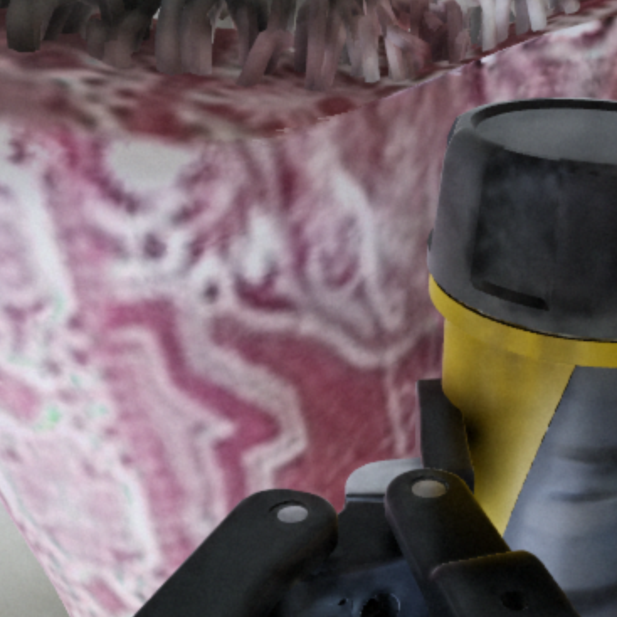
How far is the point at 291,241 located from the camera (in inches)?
8.72

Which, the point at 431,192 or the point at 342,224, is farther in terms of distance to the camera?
the point at 431,192

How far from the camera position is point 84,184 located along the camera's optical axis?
19.7cm

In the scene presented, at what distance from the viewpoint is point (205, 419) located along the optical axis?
0.762ft

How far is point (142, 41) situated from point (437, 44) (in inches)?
3.32

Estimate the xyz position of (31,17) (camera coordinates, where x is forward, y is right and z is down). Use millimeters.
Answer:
(229, -71, -75)

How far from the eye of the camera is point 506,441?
0.14m

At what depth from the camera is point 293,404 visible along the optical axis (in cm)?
24.4

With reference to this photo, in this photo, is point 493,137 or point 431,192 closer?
point 493,137

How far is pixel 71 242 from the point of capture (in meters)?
0.20

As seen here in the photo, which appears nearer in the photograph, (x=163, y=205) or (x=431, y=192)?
(x=163, y=205)

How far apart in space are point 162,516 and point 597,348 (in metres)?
0.15

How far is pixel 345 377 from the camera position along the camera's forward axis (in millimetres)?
255

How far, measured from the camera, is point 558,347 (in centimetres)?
12.5

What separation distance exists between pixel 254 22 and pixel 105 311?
0.09m

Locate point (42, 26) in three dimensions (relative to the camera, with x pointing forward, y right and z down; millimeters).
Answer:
(237, -71, -76)

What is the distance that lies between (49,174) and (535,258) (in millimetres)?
118

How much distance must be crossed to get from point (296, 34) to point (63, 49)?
62mm

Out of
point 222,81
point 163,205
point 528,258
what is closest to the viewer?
point 528,258

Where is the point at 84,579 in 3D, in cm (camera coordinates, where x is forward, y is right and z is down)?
(27.9, -6.7, 8.2)

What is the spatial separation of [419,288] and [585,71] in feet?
0.27

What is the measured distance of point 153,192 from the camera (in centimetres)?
19.8

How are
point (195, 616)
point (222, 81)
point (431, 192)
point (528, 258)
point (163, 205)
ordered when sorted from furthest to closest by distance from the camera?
point (431, 192) > point (222, 81) > point (163, 205) > point (528, 258) > point (195, 616)
